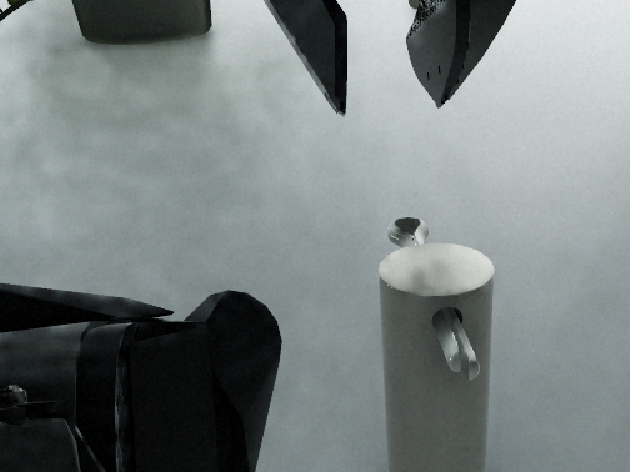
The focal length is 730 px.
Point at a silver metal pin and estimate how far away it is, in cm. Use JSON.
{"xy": [435, 467], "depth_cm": 13.4}
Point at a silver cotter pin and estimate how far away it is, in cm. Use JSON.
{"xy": [451, 341], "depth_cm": 11.2}
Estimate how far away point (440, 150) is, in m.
0.380
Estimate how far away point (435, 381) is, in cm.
12.5
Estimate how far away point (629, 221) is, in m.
0.296
